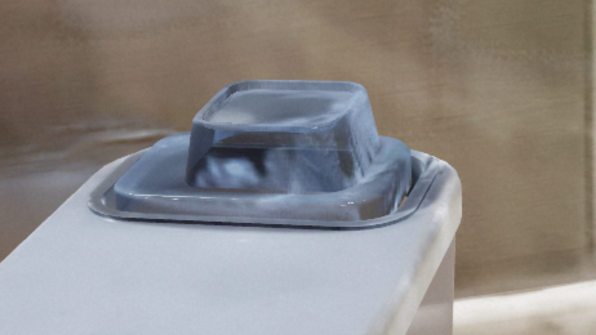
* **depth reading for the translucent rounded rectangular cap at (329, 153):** 41.9 cm
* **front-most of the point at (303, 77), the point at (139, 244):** the point at (139, 244)
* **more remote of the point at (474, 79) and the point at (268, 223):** the point at (474, 79)
